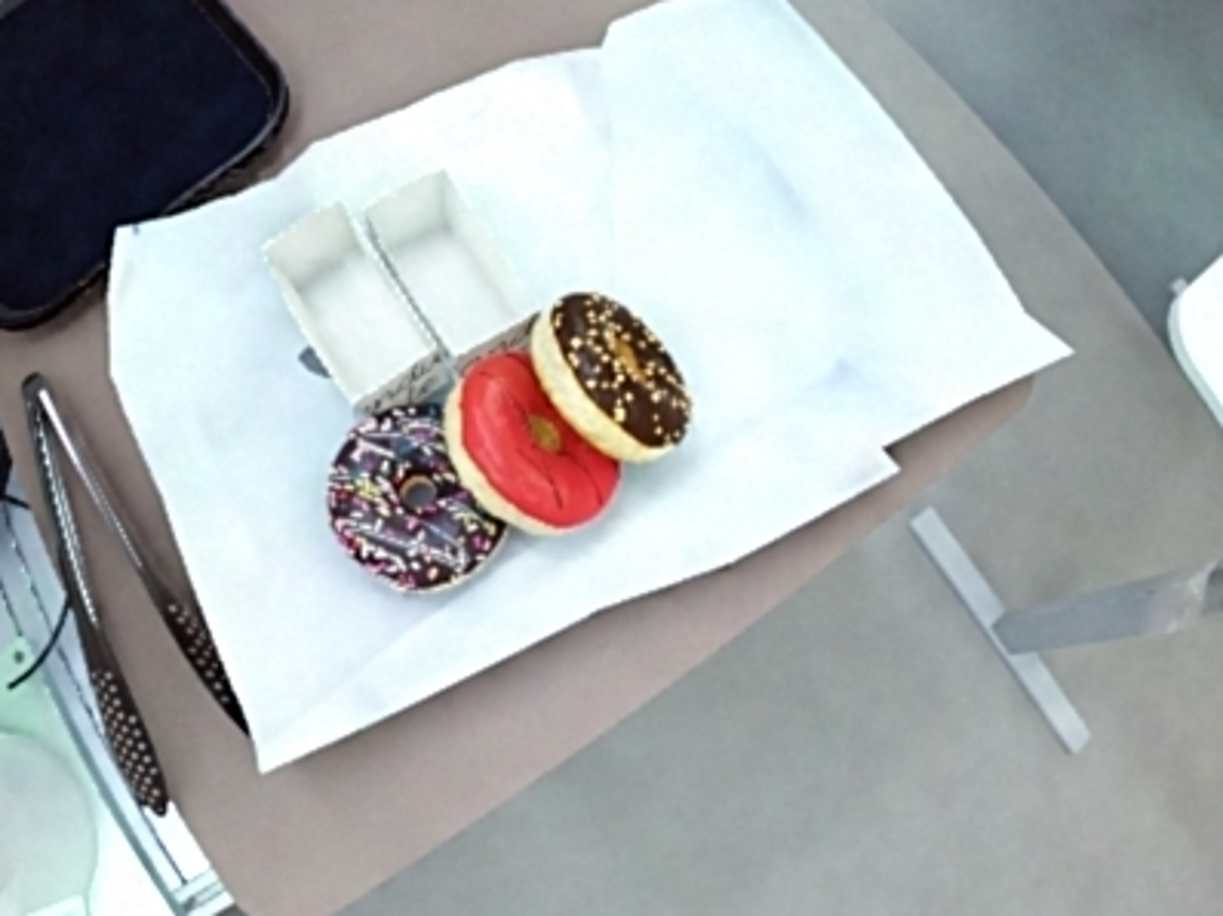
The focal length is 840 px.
which is nearer, the dark blue tray seen at 50,179 or the donut seen at 585,382
a) the donut b) the dark blue tray
Answer:
a) the donut
Planning a pinch grasp on the donut seen at 585,382: how wide is it?
a) 377 mm b) 186 mm c) 761 mm d) 92 mm
Answer:
d) 92 mm
Compare the depth of the chocolate donut seen at 419,554 and the paper donut holder seen at 327,262. Which is farther?
a) the chocolate donut b) the paper donut holder
Answer:
b) the paper donut holder
